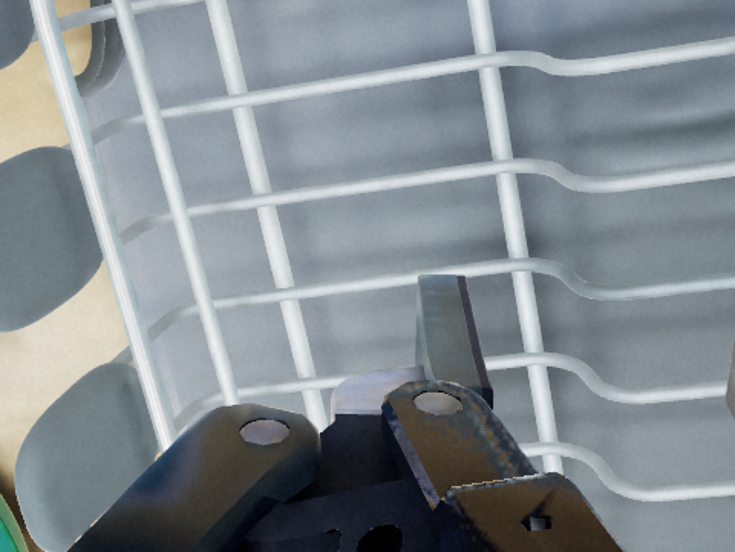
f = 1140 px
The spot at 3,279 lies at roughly 26.7 cm from the camera.
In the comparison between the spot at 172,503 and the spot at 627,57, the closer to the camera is the spot at 172,503.
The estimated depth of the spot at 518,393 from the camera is 37.3 cm.
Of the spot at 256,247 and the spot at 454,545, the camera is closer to the spot at 454,545.
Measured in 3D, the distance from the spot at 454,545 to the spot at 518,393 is 27.8 cm.
